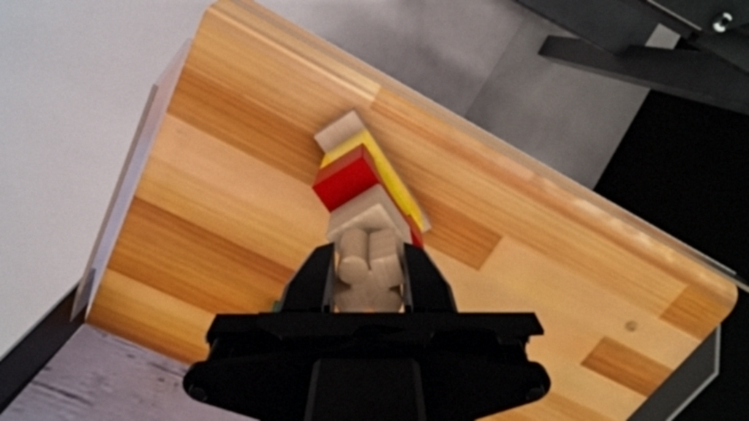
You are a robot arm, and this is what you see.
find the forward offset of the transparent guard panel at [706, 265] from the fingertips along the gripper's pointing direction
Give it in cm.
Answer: about 9.4 centimeters
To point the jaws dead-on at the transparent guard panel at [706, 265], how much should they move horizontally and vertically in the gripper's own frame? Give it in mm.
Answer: right 210 millimeters and down 50 millimeters
